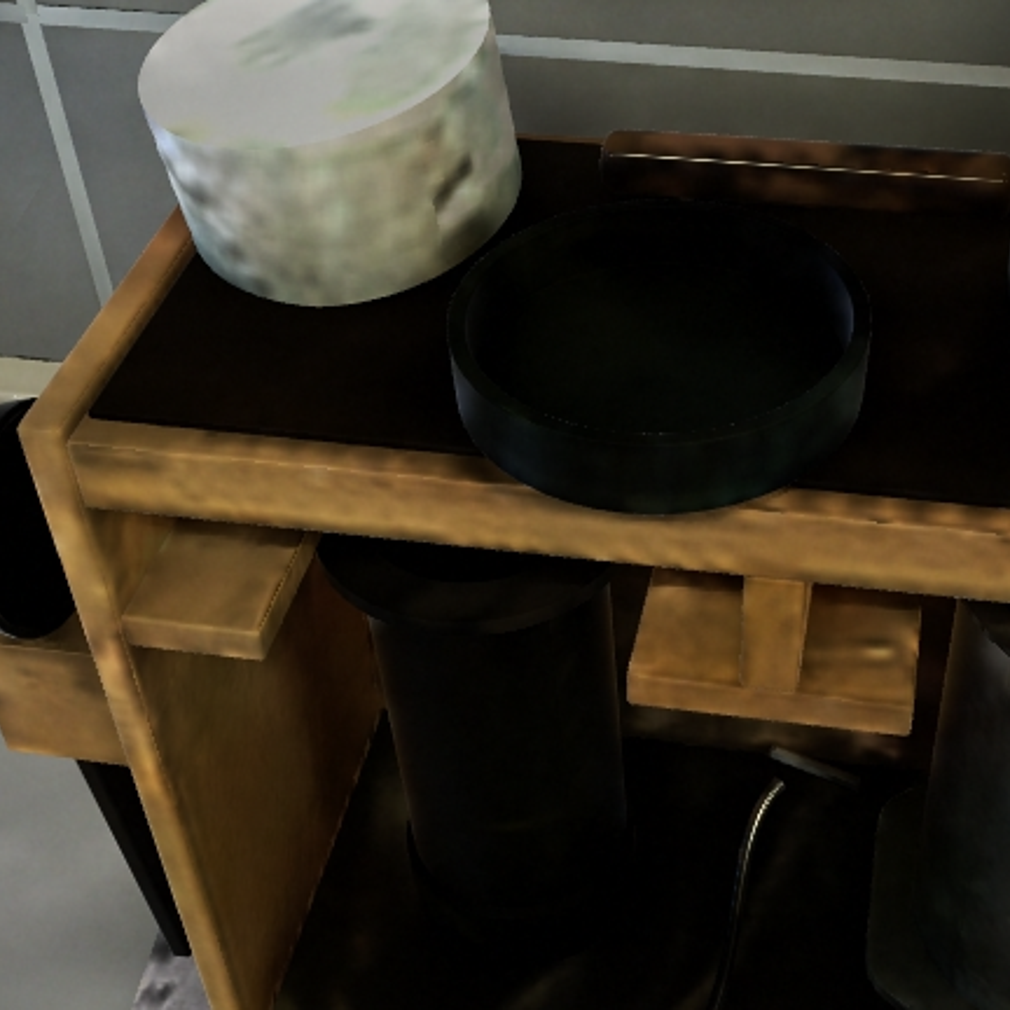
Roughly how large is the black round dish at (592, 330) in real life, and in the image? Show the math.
Real size ≈ 6.6 cm
Opposite edges: (451, 356), (867, 356)
Size in pixels = 867 - 451 = 416 px
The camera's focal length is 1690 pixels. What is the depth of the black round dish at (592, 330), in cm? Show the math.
Depth = focal length × real size / size in pixels = 1690 × 6.6 / 416 = 26.8 cm
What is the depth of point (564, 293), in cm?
30.1
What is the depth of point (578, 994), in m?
0.41
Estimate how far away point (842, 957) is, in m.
0.42
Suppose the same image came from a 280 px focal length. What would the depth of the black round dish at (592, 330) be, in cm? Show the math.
Depth = focal length × real size / size in pixels = 280 × 6.6 / 416 = 4.4 cm
